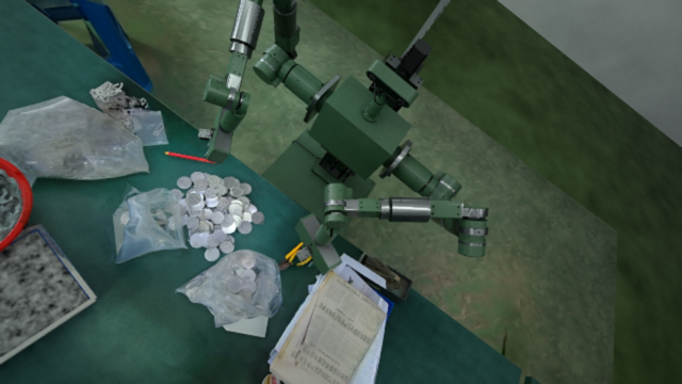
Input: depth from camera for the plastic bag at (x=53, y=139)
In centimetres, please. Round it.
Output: 88
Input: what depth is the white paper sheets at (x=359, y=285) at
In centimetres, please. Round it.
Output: 100
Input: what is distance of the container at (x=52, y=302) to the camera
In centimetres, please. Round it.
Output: 75
